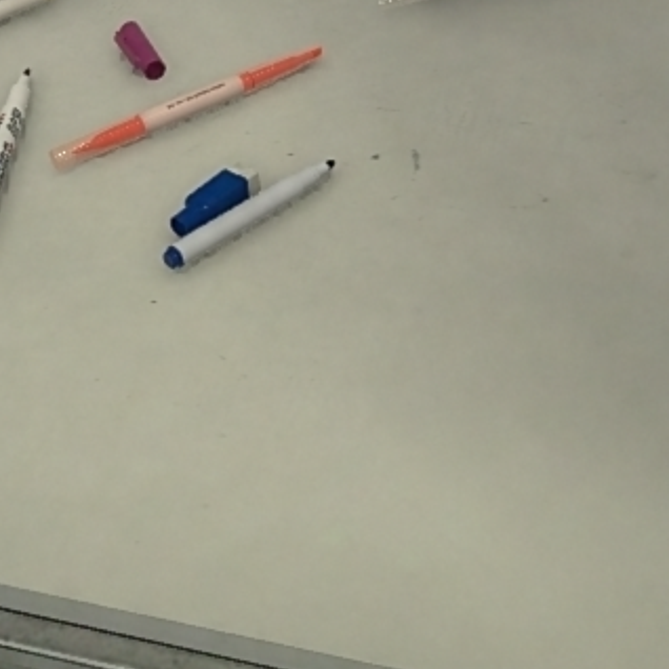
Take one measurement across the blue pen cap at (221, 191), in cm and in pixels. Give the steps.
Real size ~ 4.2 cm
Edges: (170, 223), (258, 170)
Size in pixels = sqrt((258 - 170)**2 + (223 - 170)**2) = 103 px
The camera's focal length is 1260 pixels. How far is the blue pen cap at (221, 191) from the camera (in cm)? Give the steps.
Depth = focal length * real size / size in pixels = 1260 * 4.2 / 103 = 51.4 cm
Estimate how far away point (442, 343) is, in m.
0.423
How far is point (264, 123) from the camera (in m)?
0.545
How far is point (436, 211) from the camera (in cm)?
48.2
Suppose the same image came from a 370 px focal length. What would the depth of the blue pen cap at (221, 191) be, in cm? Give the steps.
Depth = focal length * real size / size in pixels = 370 * 4.2 / 103 = 15.1 cm
